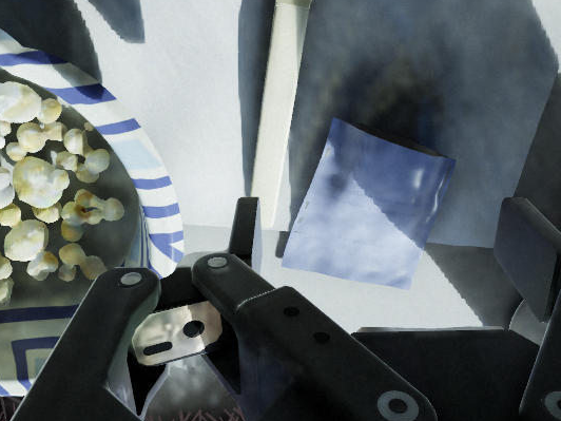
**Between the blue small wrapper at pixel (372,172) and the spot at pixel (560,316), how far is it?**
approximately 9.4 centimeters

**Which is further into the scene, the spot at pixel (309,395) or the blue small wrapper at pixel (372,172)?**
the blue small wrapper at pixel (372,172)

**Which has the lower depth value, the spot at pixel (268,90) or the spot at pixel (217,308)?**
the spot at pixel (217,308)

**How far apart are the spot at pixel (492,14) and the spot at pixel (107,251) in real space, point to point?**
approximately 17.9 centimeters

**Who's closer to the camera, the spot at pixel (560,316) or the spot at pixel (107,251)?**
the spot at pixel (560,316)

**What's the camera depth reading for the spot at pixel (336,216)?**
approximately 20.0 centimeters

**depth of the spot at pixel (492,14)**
approximately 17.7 centimeters

